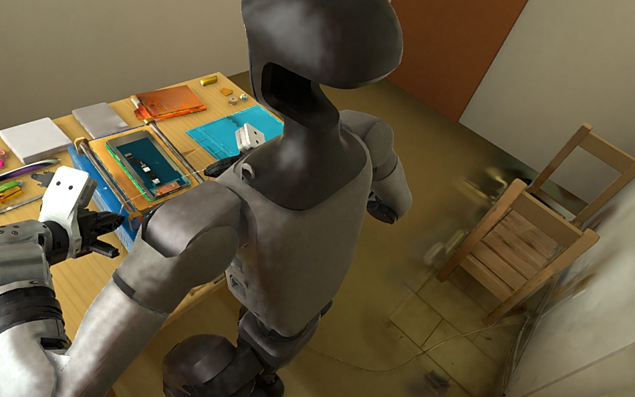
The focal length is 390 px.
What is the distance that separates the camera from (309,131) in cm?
38.4

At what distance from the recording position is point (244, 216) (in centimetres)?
41.1

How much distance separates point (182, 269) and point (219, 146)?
60.4cm

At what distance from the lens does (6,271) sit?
39.7 centimetres

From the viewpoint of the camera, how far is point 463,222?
2.06 meters

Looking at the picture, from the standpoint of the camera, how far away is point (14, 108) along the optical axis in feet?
5.52

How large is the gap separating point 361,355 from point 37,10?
1.81 meters

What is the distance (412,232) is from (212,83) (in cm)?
123.6

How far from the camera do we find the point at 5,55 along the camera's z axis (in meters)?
1.54

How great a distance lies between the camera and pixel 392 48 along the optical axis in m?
0.31

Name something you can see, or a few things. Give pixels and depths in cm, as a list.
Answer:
- phone screen (145,159): 68.9 cm
- white square box (25,136): 79.1 cm
- orange flat package (149,107): 93.9 cm

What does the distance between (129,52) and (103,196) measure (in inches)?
60.62

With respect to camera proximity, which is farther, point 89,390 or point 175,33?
point 175,33

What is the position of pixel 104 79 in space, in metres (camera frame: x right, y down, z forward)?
(-1.028, -0.577, 1.899)

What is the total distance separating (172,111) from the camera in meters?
0.95

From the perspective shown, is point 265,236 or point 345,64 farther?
point 265,236

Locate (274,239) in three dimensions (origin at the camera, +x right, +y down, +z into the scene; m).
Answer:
(-0.045, 0.043, 0.404)

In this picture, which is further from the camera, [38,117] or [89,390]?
[38,117]
